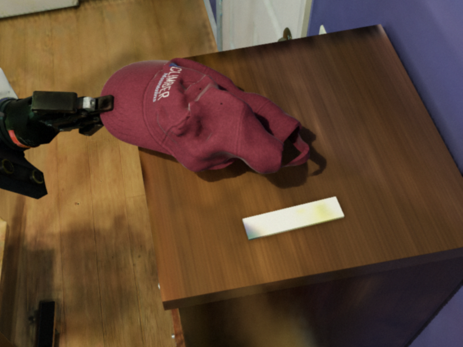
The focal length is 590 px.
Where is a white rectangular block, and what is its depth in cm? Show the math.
Pixel: (260, 223)
Edge pixels: (245, 229), (340, 206)
Apparent size = √((340 − 245)² + (229 − 206)²) = 98 px
Actual size ≈ 12.3 cm
Distance = focal length × actual size ÷ apparent size = 590 × 12.3 ÷ 98 = 74.1 cm
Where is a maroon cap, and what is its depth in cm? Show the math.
Pixel: (149, 105)
Edge pixels: (108, 79), (303, 163)
Apparent size = √((303 − 108)² + (163 − 79)²) = 212 px
Actual size ≈ 28.8 cm
Distance = focal length × actual size ÷ apparent size = 590 × 28.8 ÷ 212 = 80.2 cm
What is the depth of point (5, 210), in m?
2.44
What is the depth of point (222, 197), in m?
0.76
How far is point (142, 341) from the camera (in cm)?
208.5
